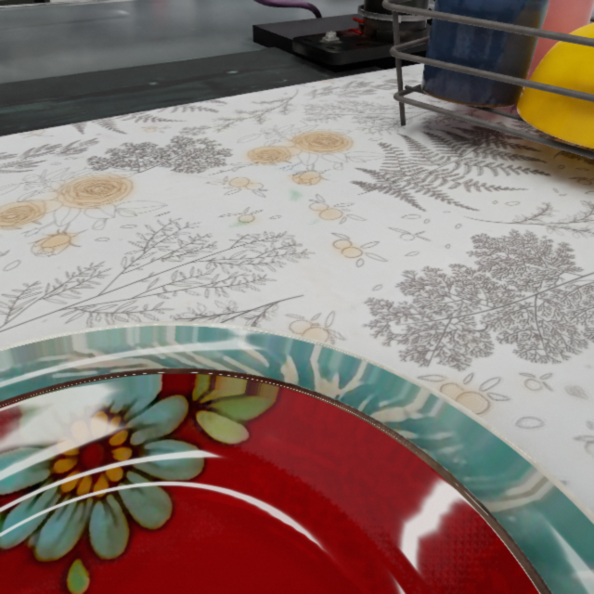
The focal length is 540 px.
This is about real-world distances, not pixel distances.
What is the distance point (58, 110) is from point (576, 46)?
1.125ft

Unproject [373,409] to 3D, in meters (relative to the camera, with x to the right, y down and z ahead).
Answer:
(0.021, 0.030, 0.146)

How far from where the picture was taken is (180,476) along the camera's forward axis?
0.133 metres

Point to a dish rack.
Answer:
[499,77]

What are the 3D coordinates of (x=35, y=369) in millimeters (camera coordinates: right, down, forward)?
(-74, 21, 153)

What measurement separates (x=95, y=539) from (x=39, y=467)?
24 millimetres

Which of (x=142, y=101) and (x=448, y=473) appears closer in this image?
(x=448, y=473)

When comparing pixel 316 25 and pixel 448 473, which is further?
pixel 316 25

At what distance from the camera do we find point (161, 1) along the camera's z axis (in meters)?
0.781

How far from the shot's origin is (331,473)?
12.8 cm

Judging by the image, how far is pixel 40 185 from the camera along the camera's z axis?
299mm

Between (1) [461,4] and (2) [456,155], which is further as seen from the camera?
(2) [456,155]

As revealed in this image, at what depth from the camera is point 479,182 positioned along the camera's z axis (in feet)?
1.027

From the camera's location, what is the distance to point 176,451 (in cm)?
13.6

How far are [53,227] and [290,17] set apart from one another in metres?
0.568

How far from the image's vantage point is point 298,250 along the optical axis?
25.1cm

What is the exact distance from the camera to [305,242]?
0.256 metres

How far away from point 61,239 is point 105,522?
0.543 ft
